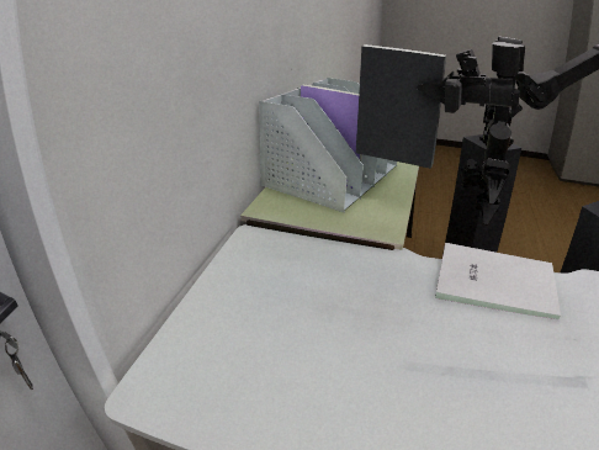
how far is the surface at (353, 168) from the black book @ (383, 90) in real life
(Unit: meters) Answer in JSON.
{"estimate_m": 0.242}
So how far is the surface at (445, 305) from the desk file rack @ (291, 110) in meters? Answer in JSON.
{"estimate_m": 0.565}
The black book @ (383, 90) is how far from the camera in meters? Answer in JSON.
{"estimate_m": 0.922}
What's the distance from my viewpoint to the desk file rack @ (291, 110) in meters? Answer in JSON.
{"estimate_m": 1.028}
How long would a straight line from the surface at (94, 206) to the surface at (317, 439) be in meters? Answer in JSON.
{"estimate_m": 0.450}
Compare the depth of the surface at (297, 123) and the surface at (94, 206); which is closer to the camera? Answer in JSON.
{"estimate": "surface at (94, 206)"}
Is the distance from the camera to the surface at (312, 136) greater than the distance to the surface at (445, 305)? Answer in JSON.
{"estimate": true}
Going by depth from the camera, is the surface at (353, 168) the nearer one relative to the surface at (317, 439)? Answer in JSON.
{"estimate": false}
